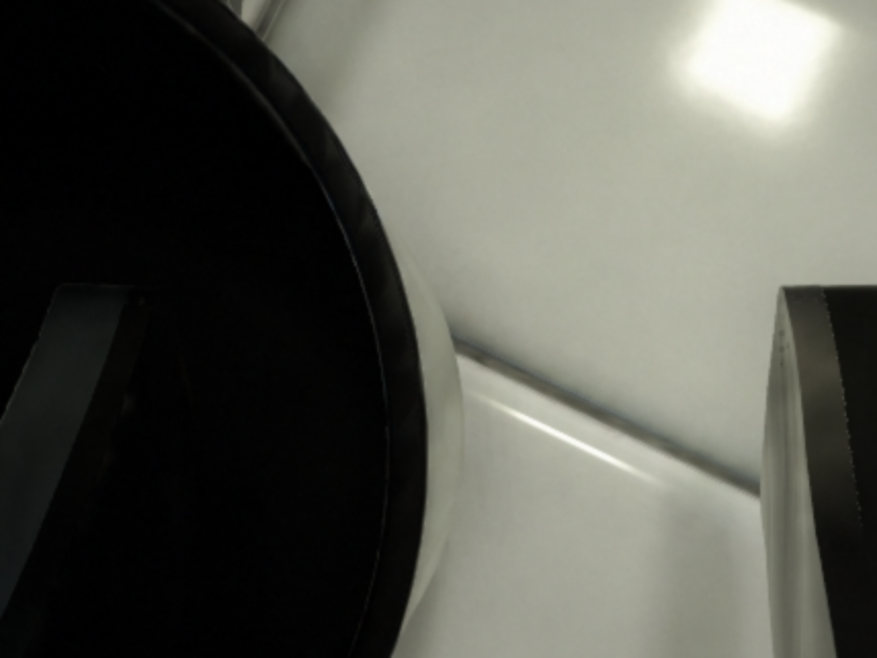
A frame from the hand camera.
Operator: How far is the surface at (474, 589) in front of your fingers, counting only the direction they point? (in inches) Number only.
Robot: 0.9
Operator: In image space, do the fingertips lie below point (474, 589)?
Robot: no
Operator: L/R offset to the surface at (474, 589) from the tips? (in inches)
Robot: left by 0.2
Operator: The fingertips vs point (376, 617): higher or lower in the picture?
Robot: higher
